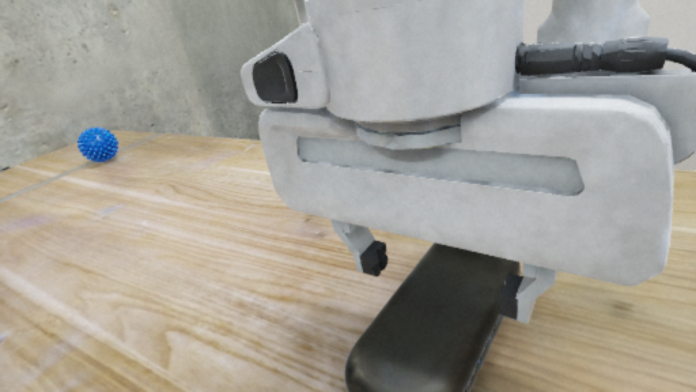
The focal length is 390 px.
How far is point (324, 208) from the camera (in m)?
0.235
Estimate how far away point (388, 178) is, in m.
0.196
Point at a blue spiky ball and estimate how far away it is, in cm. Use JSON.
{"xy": [89, 144], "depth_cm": 70.7}
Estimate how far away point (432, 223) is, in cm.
19.3
